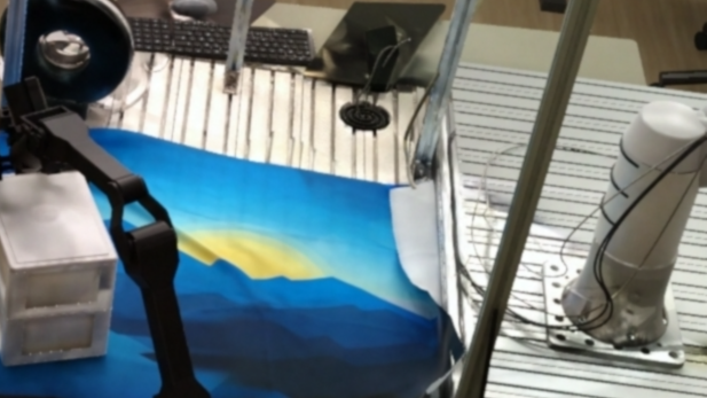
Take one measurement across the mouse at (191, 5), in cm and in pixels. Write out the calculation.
Physical size ≈ 9.7 cm
Opposite edges: (169, 5), (216, 5)
Apparent size = 216 - 169 = 47 px
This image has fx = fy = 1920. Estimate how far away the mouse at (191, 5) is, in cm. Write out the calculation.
Distance from the camera = focal length * physical size / apparent size = 1920 * 9.7 / 47 = 396.3 cm
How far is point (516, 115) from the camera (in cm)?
361.3
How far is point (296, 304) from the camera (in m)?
3.22
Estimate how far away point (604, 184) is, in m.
3.46
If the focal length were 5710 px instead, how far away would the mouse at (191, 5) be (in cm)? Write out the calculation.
Distance from the camera = focal length * physical size / apparent size = 5710 * 9.7 / 47 = 1178.4 cm
